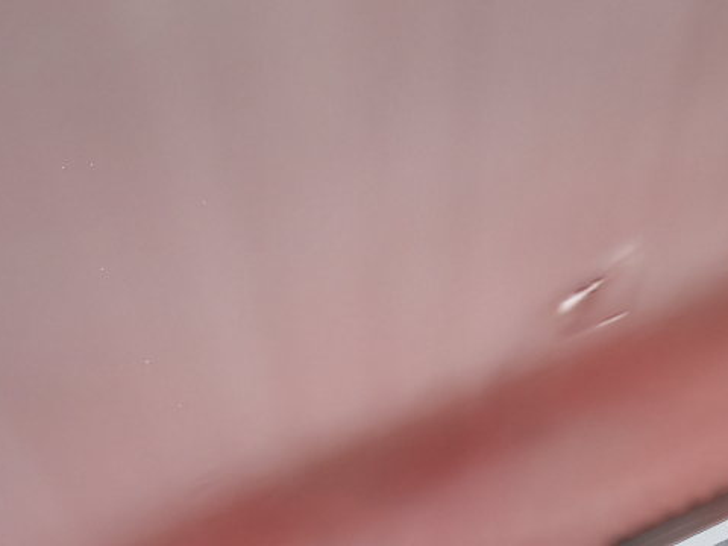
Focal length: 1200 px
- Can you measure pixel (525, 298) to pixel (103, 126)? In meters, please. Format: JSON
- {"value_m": 0.38}
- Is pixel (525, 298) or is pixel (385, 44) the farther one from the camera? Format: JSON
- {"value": "pixel (525, 298)"}
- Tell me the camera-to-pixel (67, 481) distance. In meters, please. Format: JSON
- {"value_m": 0.75}
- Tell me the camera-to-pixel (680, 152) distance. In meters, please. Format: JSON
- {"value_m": 0.75}
